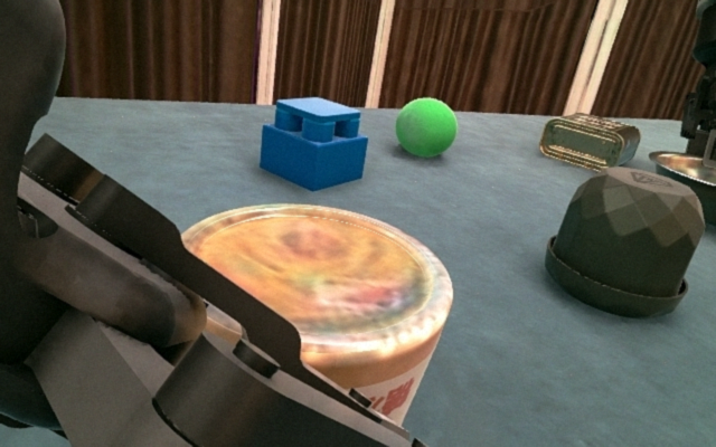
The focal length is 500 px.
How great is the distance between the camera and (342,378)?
0.396ft

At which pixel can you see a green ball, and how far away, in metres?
(431, 131), 0.502 metres

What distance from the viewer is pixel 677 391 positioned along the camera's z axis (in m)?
0.232

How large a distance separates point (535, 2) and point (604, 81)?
0.797 feet

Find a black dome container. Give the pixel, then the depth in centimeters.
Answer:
(641, 214), 26.7 centimeters

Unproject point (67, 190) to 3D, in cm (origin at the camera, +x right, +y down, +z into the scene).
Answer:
(-5.8, -0.7, 9.9)

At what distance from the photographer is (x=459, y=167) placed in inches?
20.42

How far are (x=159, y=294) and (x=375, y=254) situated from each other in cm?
10.6

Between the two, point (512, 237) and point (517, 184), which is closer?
point (512, 237)

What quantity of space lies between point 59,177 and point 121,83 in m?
0.795

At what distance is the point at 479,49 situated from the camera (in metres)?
1.224

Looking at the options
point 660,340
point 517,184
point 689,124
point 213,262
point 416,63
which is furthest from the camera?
point 416,63

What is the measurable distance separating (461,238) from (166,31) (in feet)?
2.176

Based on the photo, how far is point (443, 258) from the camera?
32.1 centimetres

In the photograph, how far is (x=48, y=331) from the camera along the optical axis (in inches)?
2.41

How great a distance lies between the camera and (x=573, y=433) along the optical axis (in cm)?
19.9

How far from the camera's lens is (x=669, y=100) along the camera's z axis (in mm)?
1142

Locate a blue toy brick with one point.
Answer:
(295, 148)

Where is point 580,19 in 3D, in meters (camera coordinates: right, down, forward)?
(0.504, -0.464, 1.130)

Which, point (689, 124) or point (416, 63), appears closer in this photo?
point (689, 124)
